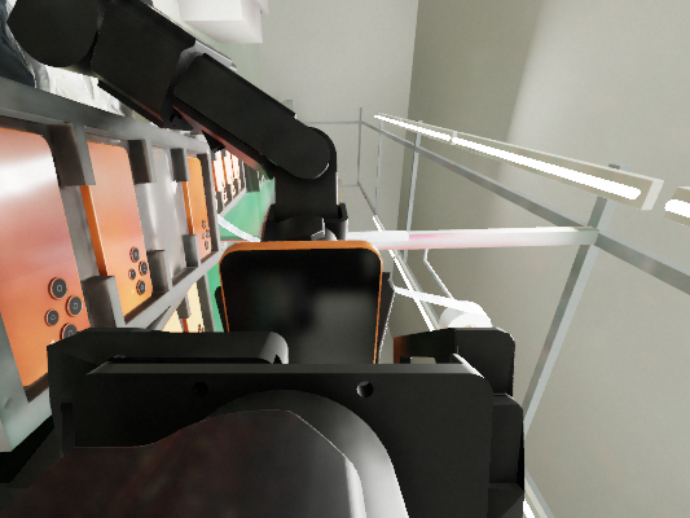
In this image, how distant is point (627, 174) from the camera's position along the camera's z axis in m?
0.987

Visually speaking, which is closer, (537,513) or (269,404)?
(269,404)

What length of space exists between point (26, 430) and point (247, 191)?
1.280 meters

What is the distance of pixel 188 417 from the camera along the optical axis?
7.8 centimetres

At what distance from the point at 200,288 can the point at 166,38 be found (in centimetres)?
55.0

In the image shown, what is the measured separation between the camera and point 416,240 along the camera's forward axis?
1.071m

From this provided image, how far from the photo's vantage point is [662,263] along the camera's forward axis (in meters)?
0.930

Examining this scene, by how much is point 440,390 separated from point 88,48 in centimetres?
38.6

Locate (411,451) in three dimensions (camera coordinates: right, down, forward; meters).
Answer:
(0.016, 0.047, 0.083)

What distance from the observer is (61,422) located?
97mm

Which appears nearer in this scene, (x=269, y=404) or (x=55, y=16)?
(x=269, y=404)

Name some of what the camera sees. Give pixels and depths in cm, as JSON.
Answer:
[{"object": "grey metal bar", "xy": [488, 241], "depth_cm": 109.6}]

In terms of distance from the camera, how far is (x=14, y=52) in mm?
499

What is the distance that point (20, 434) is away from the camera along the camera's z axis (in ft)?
0.615

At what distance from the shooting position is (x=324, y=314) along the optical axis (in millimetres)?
168

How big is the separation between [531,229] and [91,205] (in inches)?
45.93

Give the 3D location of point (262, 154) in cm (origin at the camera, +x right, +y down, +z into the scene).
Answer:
(-7.5, -9.3, 28.9)

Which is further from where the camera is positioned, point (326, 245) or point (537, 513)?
point (537, 513)
